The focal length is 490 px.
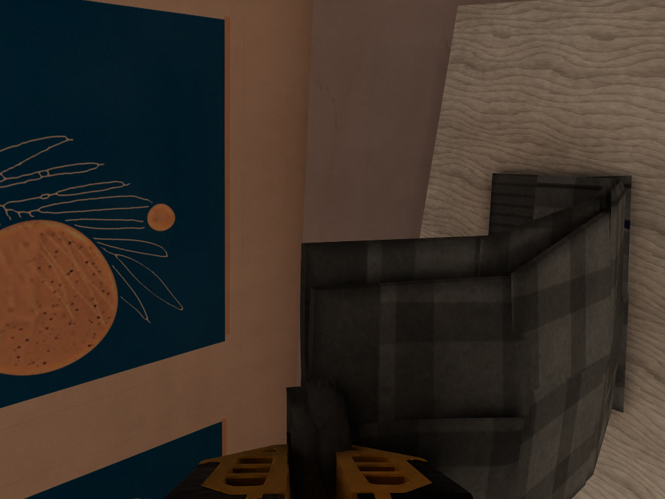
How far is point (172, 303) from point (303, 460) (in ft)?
1.612

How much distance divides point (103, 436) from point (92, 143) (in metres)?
0.356

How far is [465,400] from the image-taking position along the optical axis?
0.179 meters

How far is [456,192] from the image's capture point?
38.5 centimetres

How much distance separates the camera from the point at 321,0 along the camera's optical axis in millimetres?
608

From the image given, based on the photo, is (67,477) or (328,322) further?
(67,477)

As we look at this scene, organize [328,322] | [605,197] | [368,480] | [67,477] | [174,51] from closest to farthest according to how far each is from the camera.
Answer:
[368,480]
[328,322]
[605,197]
[174,51]
[67,477]

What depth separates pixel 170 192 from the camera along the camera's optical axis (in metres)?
0.566

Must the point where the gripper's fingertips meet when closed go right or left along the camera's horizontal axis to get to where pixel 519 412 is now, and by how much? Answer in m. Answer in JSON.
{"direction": "right", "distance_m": 0.074}

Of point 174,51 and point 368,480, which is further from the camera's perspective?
point 174,51

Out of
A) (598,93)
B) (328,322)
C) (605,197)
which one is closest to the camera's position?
(328,322)

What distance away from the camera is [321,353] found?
16.9 cm

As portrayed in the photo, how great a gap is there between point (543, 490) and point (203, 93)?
1.664 feet

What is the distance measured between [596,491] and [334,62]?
1.644ft

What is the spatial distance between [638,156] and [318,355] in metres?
0.233

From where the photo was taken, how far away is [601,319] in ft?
0.756

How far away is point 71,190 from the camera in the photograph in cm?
49.2

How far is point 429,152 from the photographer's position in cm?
52.1

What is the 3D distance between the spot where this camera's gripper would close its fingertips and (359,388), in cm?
3.1

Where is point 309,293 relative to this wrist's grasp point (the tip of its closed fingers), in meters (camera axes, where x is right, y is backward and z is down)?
(-0.001, -0.002, -0.059)

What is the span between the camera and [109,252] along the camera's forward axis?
1.755 feet

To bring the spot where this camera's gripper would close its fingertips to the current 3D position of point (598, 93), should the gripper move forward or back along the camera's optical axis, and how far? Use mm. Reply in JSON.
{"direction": "forward", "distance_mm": 131}

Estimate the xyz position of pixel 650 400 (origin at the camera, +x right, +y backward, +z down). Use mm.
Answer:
(186, -308, 89)

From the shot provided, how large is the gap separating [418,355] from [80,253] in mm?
455

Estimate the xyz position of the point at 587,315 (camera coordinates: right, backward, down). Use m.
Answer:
(0.108, -0.220, 0.028)

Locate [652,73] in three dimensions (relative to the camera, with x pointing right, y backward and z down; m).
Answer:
(0.172, -0.282, -0.095)

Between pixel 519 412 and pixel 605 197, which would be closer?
pixel 519 412
